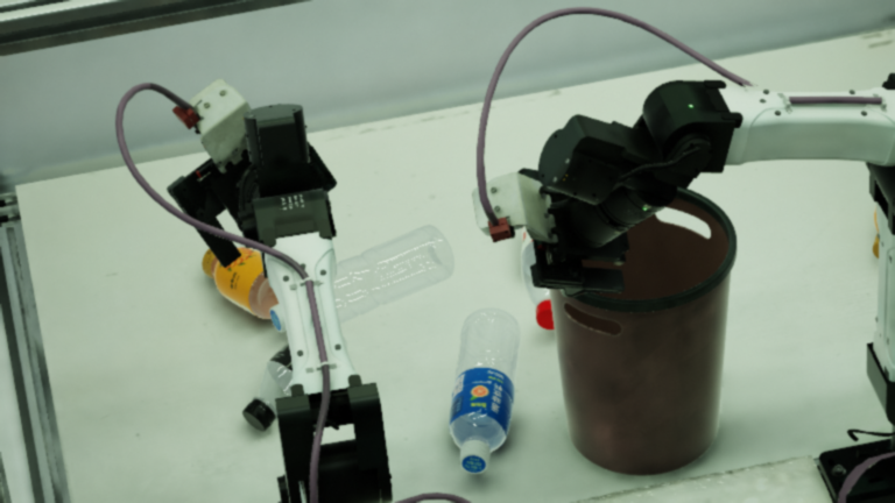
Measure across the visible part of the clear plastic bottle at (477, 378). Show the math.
Physical size ≈ 6.6 cm
Edge pixels: (454, 376), (514, 383)
Apparent size = √((514 − 454)² + (383 − 376)²) = 60 px
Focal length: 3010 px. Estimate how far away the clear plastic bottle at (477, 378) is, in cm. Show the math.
Distance from the camera = focal length × physical size / apparent size = 3010 × 6.6 / 60 = 331.1 cm
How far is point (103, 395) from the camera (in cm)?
328.4
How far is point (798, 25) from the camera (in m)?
3.71
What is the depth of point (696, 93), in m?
2.75
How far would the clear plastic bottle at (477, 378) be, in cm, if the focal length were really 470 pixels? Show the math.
Distance from the camera = focal length × physical size / apparent size = 470 × 6.6 / 60 = 51.7 cm
